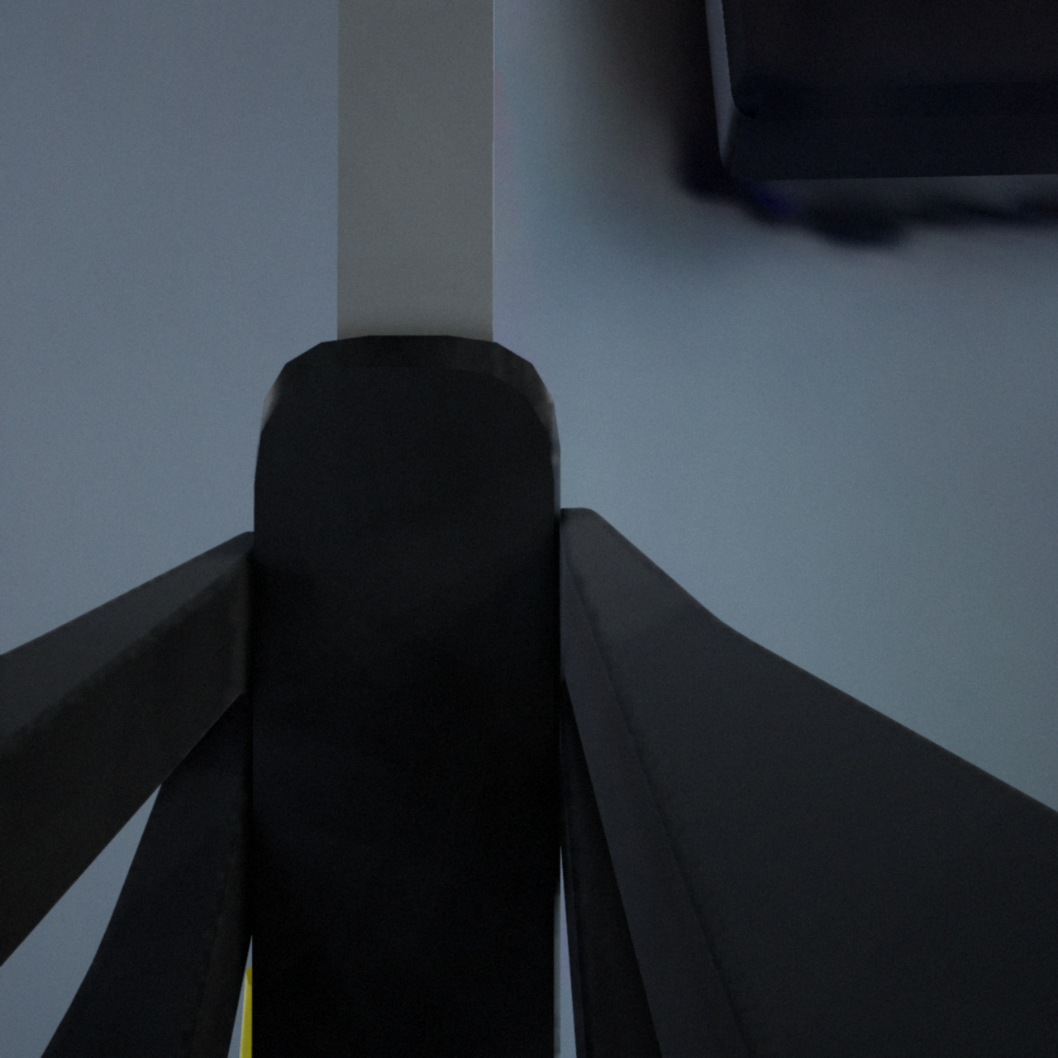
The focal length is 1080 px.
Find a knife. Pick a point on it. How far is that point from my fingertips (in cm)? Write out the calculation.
Where the fingertips would meet: at (421, 584), depth ≈ 9.5 cm
Knife: at (381, 758), depth ≈ 8.2 cm
Ahead = object depth - fingertip depth = 8.2 - 9.5 = -1.3 cm
Right of the fingertips ≈ -0.2 cm
Down from the fingertips ≈ 1.3 cm
Distance = sqrt(ahead^2 + right^2 + down^2) = sqrt((-1.3)^2 + (-0.2)^2 + 1.3^2) = 1.8 cm
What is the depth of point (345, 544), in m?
0.082
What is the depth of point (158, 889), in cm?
7.7
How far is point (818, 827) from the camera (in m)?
0.035
